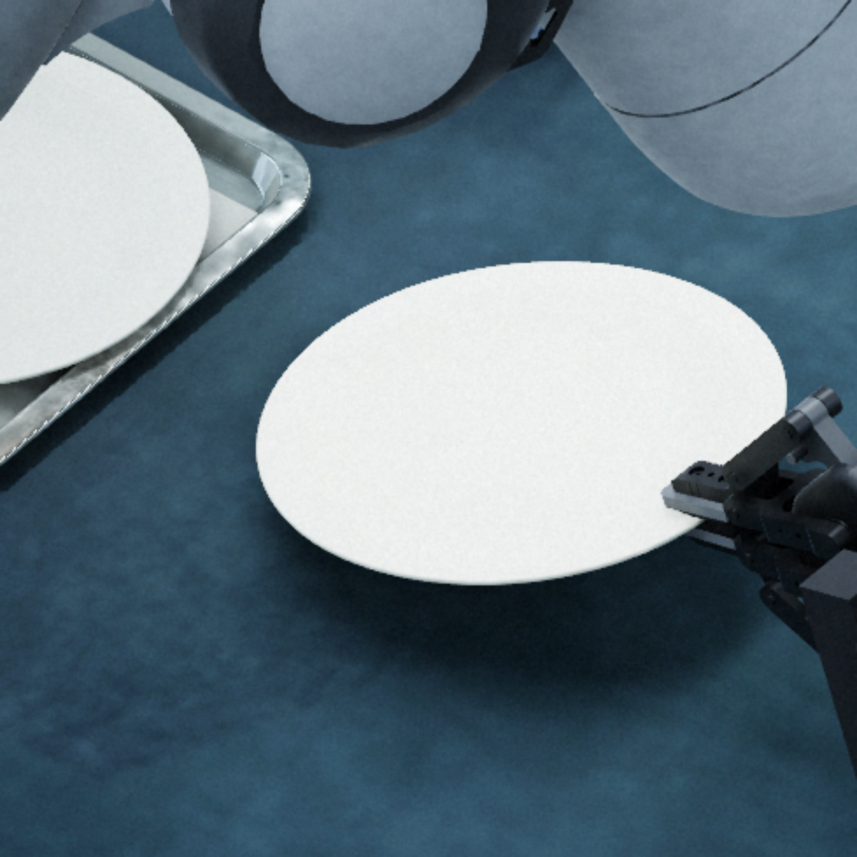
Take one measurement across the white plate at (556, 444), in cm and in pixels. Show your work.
True span ≈ 21.1 cm
Edges: (257, 460), (786, 385)
Span in pixels = sqrt((786 - 257)^2 + (460 - 385)^2) = 534 px
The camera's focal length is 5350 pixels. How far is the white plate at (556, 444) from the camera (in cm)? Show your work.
Depth = focal length * true span / span in pixels = 5350 * 21.1 / 534 = 211.4 cm
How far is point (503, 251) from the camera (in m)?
2.246
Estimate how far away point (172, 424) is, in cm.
216.9
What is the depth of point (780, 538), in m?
2.012
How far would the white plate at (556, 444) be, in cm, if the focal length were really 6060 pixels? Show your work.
Depth = focal length * true span / span in pixels = 6060 * 21.1 / 534 = 239.4 cm
